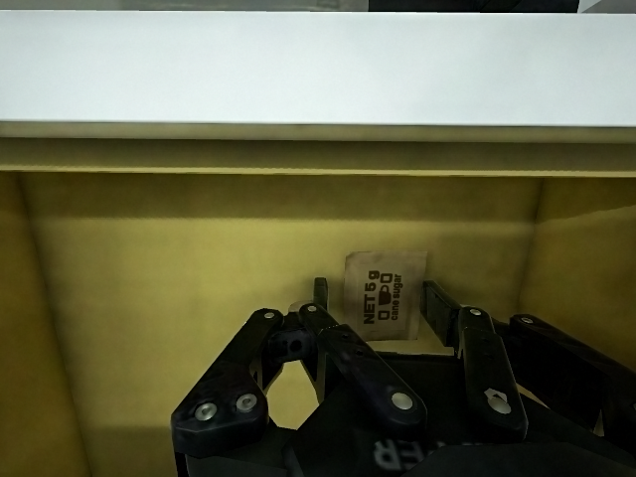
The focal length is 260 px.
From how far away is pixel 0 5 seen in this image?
752mm

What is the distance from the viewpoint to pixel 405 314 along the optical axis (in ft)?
0.56

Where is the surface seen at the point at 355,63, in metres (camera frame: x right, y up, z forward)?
(0.007, 0.033, 0.048)

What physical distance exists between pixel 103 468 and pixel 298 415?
0.17 meters

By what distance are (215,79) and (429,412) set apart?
93mm

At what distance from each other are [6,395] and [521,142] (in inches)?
10.86

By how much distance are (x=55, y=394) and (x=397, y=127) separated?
10.50 inches

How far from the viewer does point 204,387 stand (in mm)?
74

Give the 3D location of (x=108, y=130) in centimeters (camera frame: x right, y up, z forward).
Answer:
(-4.9, 2.5, 6.1)

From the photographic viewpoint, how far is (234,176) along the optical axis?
0.502 feet

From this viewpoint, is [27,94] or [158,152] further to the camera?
[158,152]

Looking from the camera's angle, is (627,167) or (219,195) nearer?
(627,167)

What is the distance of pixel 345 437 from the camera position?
6.3 centimetres

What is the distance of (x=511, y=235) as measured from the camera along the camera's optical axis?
0.523 ft

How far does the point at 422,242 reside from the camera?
0.529 ft

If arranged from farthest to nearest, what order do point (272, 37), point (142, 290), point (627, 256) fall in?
point (142, 290) → point (627, 256) → point (272, 37)

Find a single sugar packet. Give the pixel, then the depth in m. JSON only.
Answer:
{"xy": [381, 294], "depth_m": 0.166}

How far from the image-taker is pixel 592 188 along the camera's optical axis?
0.408 feet
